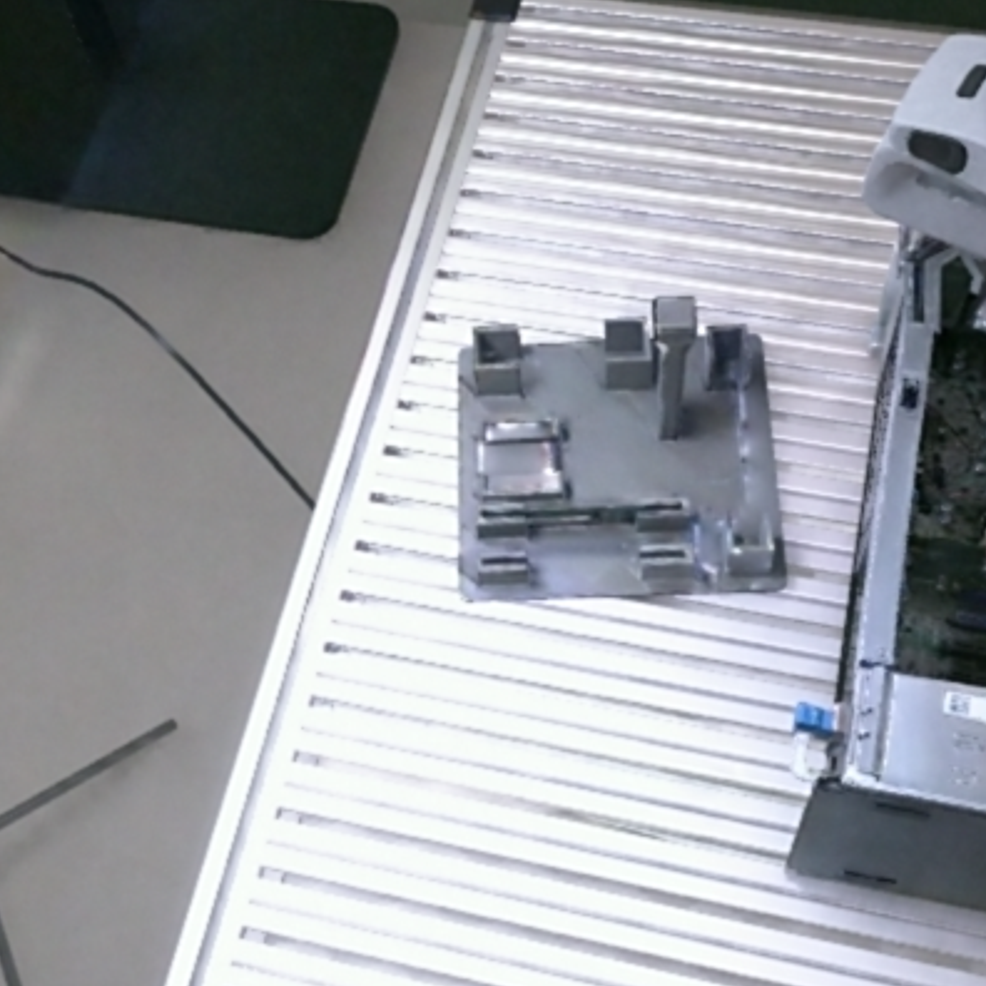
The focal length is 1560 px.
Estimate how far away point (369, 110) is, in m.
2.325
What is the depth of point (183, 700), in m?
1.961
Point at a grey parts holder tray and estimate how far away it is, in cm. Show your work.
Location: (596, 436)
Edge pixels: (458, 453), (771, 442)
Size in pixels = sqrt((771 - 458)^2 + (453 - 442)^2) = 313 px
True size ≈ 22.2 cm
Distance from the camera = focal length * true size / size in pixels = 1560 * 22.2 / 313 = 110.6 cm
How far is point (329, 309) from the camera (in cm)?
220.9
